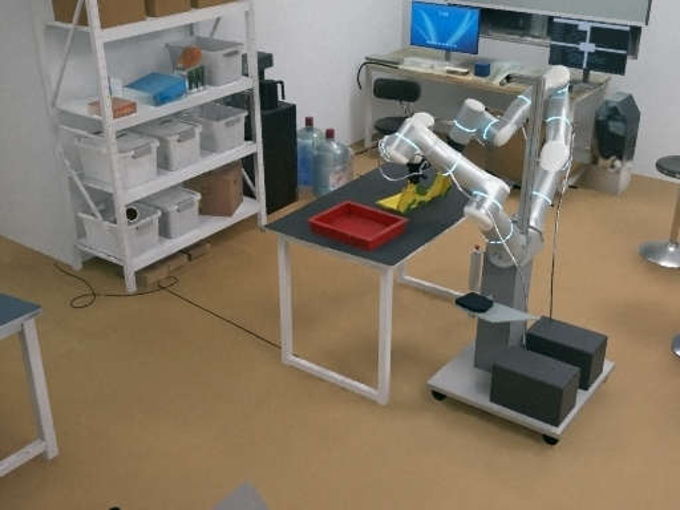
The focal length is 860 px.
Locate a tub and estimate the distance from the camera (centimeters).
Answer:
(341, 217), 392.7 centimeters

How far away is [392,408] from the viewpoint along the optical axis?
3867 millimetres

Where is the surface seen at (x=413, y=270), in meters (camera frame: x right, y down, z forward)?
(0.438, 0.091, 5.096)

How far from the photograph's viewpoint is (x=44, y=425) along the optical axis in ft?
11.353

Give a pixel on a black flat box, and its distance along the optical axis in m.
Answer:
(470, 300), 3.658 m

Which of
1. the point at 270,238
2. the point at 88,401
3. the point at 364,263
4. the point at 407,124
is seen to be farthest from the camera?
the point at 270,238

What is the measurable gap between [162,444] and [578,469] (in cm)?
173.3

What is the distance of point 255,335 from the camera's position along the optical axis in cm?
439.8

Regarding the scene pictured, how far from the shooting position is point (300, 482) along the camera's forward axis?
11.229ft

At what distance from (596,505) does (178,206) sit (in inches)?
112.56

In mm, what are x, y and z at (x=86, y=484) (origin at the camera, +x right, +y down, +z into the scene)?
(-1009, 913, 3416)

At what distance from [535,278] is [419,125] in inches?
81.94

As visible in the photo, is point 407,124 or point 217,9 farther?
point 217,9

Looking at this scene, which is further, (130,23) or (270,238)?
(270,238)

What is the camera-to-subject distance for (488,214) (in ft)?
10.748

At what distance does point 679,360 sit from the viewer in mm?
4219

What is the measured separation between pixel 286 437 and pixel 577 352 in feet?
4.323

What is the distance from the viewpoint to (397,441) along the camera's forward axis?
3.655 m

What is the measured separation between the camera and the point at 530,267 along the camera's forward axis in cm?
377.5
